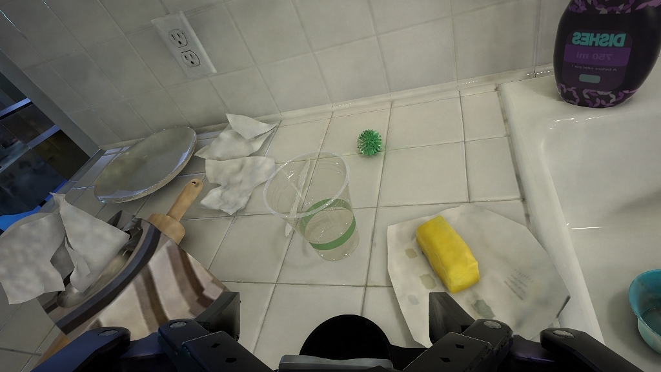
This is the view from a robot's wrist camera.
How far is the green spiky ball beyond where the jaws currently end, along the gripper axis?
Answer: 33.6 cm.
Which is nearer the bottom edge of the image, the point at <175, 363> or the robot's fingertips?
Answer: The point at <175, 363>.
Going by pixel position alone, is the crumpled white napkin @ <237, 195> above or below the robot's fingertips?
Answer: Above.
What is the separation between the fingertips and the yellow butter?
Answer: 19.5 cm.
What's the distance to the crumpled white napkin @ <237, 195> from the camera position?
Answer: 54.7 cm.
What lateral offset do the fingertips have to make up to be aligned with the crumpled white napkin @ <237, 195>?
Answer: Left by 15.1 cm.
